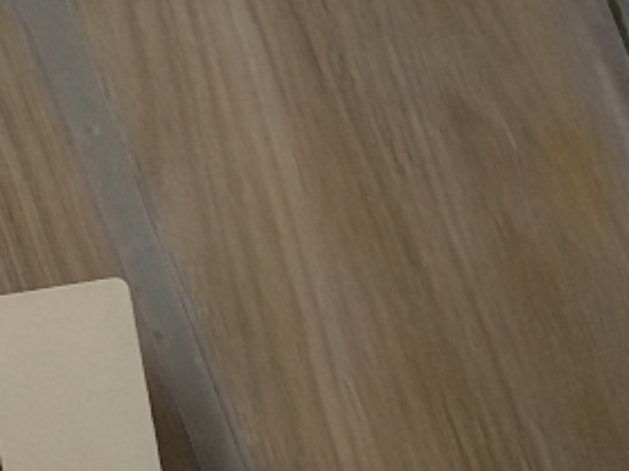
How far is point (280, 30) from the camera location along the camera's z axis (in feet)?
4.360

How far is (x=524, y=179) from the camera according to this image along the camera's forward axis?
1333 millimetres

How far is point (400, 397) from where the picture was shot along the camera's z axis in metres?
1.305

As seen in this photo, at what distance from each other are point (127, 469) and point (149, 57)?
0.781 feet

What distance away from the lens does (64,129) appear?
4.282ft

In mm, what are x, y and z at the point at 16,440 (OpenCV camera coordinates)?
(-127, 88, 1165)

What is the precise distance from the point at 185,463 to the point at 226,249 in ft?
0.343

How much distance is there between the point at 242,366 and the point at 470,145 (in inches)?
6.16

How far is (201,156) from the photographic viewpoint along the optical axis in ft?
4.305

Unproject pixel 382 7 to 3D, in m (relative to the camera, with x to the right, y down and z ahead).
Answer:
(0.033, -0.111, 1.338)

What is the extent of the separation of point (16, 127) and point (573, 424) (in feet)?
0.992

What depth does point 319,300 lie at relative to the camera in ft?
4.290

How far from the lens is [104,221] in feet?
4.264

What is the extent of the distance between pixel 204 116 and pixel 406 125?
99mm

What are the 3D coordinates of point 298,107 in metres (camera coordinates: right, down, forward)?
(-0.008, -0.062, 1.323)

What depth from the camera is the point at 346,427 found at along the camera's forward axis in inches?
51.12

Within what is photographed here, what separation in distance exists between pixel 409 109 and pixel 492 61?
0.159 feet

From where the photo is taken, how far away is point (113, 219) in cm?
130.0
